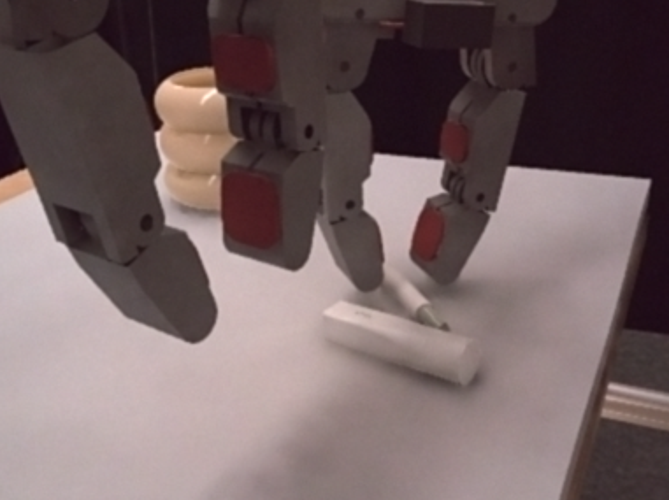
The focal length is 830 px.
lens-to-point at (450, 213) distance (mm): 498
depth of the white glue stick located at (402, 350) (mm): 437
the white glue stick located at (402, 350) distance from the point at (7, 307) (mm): 257
